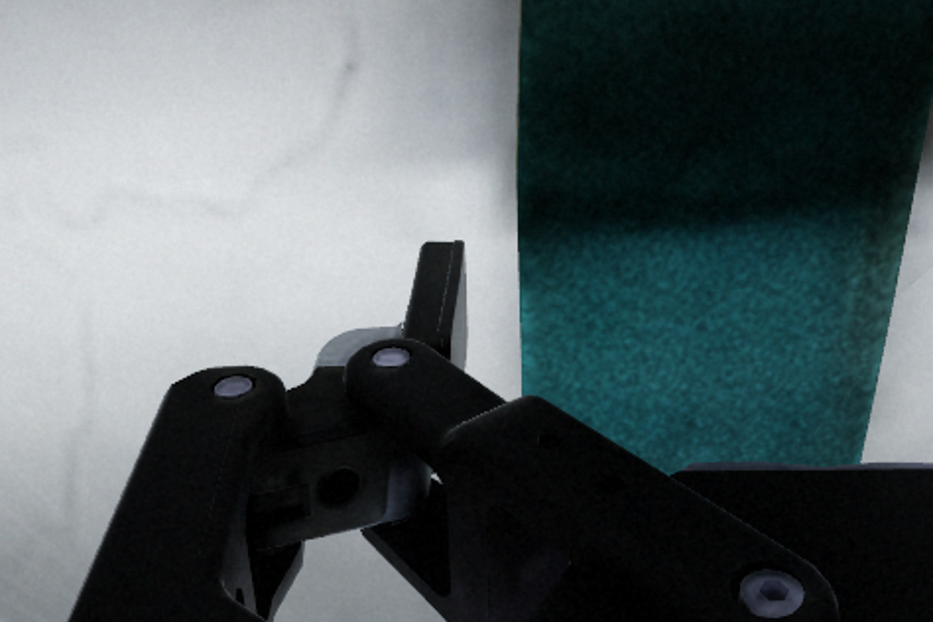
the spot at pixel x=36, y=428 lateral side relative to the gripper: left
fingertip move to the spot at pixel x=113, y=115 (metres): left by 0.11, then up by 0.03, then forward by 0.01
the spot at pixel x=288, y=343 gripper-relative location (metres): left by 0.08, then down by 0.03, then forward by 0.01
gripper line to the spot at pixel x=36, y=428, vertical (wrist cam) (metres): down by 0.05
